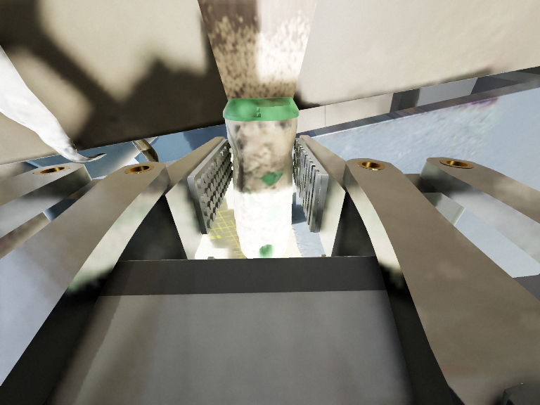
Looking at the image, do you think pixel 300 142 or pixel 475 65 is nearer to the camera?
pixel 300 142

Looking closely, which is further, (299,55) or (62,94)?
(62,94)

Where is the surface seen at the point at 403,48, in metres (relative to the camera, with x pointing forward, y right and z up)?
(0.112, 0.083, 0.095)

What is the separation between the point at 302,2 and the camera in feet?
0.205

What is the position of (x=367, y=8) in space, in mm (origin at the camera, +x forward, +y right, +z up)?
(100, 54, 108)

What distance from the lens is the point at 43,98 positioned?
0.126 metres

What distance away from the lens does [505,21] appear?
105 millimetres

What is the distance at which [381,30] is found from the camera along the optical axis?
0.349ft

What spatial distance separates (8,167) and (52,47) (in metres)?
0.358

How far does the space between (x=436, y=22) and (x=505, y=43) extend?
50 mm

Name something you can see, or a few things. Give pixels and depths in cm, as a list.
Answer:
- putty knife (259,35): 6.6 cm

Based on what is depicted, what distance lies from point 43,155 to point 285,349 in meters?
0.244

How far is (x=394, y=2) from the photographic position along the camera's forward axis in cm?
9.9

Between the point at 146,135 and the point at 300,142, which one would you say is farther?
the point at 146,135

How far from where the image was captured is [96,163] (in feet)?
1.341

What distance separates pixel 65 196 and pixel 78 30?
0.441ft

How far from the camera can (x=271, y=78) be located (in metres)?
0.075

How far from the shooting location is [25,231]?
0.297 metres
